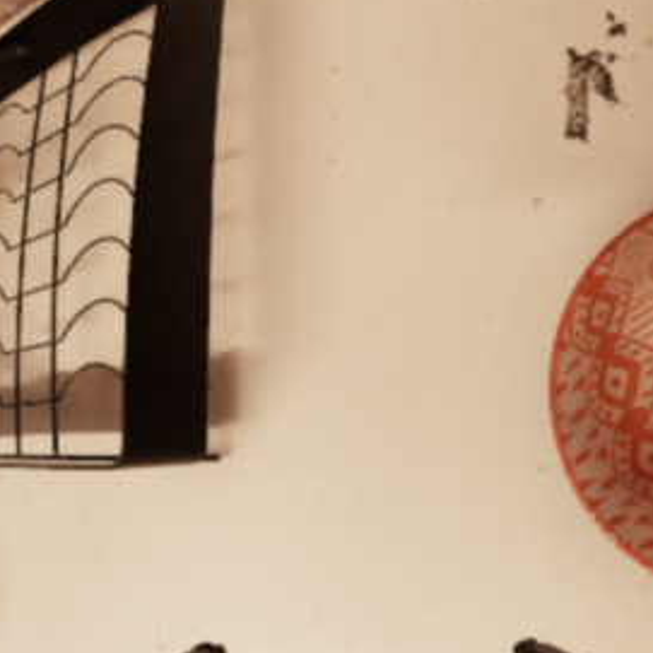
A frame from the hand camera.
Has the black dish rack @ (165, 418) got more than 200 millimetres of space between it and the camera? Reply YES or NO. YES
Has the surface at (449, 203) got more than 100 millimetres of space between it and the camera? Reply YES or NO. YES
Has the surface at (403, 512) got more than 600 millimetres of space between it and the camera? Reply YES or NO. NO
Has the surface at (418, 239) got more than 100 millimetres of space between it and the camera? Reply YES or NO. YES
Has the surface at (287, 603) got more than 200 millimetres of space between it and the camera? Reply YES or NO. YES
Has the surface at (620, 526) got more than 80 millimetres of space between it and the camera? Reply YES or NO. YES
